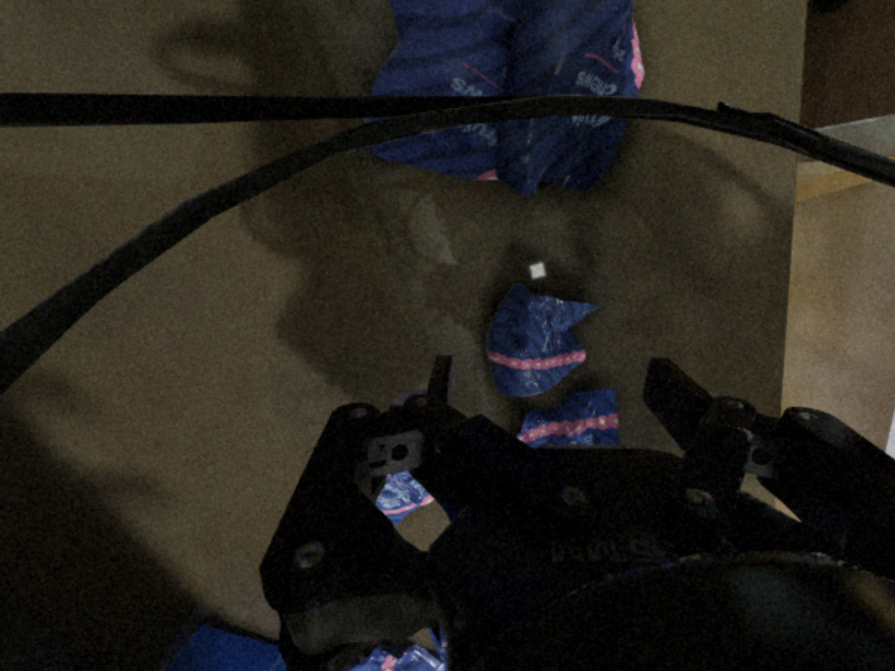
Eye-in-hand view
### Measure the sideways offset of the spot at pixel <87, 87> from the jaws.
a: 20.2 cm to the right b: 20.2 cm to the left
b

### In the approach direction, what's the distance between the fingertips and the spot at pixel <590, 401>? Give it in centimeters.
2.5 cm.

### From the jaws, how far left or right is the spot at pixel <484, 140>?
a: 2.9 cm to the right b: 2.9 cm to the left
b

### For a straight-on approach to the spot at pixel <590, 401>, what lateral and vertical repositioning does the gripper need first?
a: 3.4 cm to the right, 3.5 cm down b: 3.4 cm to the left, 3.5 cm up c: 3.4 cm to the right, 3.5 cm up d: 3.4 cm to the left, 3.5 cm down
a

### With 2 cm more along my pointing direction, would I still be short of the spot at pixel <87, 87>?
a: No b: Yes
b

### Ignoring left-right and up-down, how far ahead of the fingers along the approach axis is the spot at pixel <484, 140>? Give it in centimeters.
2.2 cm.

